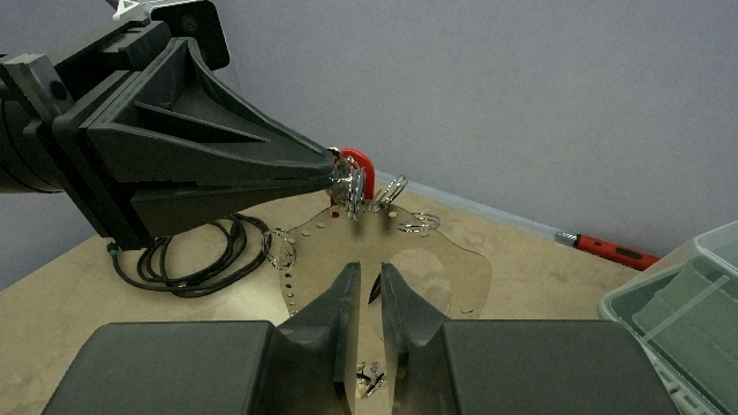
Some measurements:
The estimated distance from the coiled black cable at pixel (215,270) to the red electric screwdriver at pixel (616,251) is 607 mm.
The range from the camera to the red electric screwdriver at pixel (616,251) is 482 mm.
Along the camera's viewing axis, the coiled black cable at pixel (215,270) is 475 mm out.
